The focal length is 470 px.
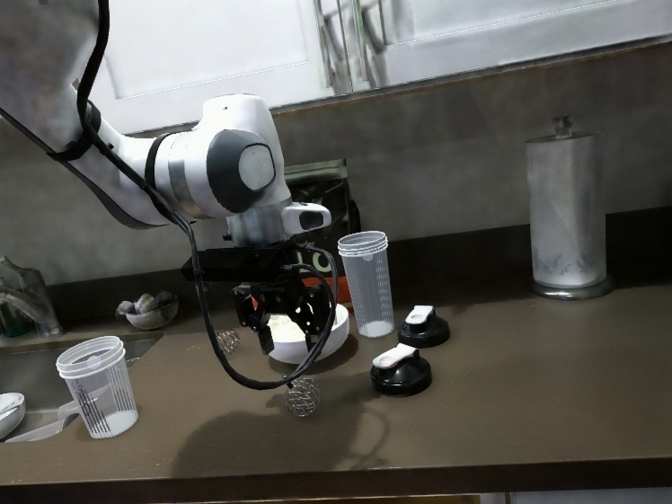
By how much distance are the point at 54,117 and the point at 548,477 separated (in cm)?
62.2

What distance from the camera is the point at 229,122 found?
511 mm

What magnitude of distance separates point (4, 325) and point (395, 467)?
1167 millimetres

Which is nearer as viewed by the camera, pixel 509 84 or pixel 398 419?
pixel 398 419

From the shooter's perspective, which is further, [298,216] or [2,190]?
[2,190]

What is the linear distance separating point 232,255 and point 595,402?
0.50 metres

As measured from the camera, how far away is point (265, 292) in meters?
0.64

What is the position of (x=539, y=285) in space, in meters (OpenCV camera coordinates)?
(0.412, 0.067, 0.958)

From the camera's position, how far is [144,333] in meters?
1.14

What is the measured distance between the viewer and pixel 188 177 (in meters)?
0.47

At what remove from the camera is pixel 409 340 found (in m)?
0.83

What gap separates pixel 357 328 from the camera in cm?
95.1

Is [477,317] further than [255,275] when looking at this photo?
Yes

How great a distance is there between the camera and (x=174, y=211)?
1.572 feet

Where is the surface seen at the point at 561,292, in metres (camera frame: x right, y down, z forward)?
(0.435, 0.078, 0.914)

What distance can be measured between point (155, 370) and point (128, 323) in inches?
13.36

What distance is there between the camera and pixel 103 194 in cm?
50.2

